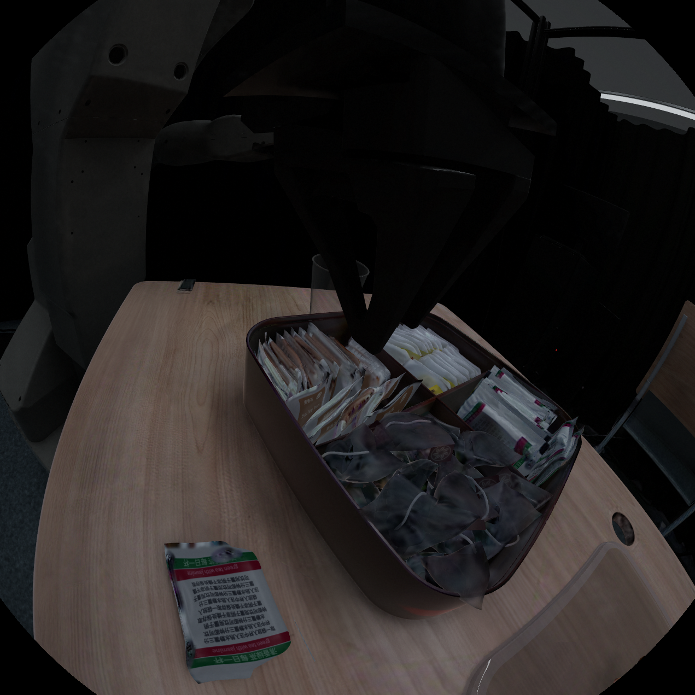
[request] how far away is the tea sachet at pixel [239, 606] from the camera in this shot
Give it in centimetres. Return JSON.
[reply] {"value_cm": 10.7}
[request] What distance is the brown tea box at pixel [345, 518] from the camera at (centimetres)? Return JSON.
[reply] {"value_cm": 13.3}
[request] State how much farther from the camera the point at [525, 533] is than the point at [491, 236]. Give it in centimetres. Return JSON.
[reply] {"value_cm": 4.9}
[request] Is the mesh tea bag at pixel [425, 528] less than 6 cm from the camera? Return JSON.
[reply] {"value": false}
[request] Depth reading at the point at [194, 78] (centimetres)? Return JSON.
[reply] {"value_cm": 77.3}
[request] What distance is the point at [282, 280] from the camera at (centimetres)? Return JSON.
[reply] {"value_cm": 156.1}
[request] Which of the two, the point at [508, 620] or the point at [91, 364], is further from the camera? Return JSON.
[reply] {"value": "point at [91, 364]"}
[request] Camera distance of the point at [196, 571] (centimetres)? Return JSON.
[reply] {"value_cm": 11.6}
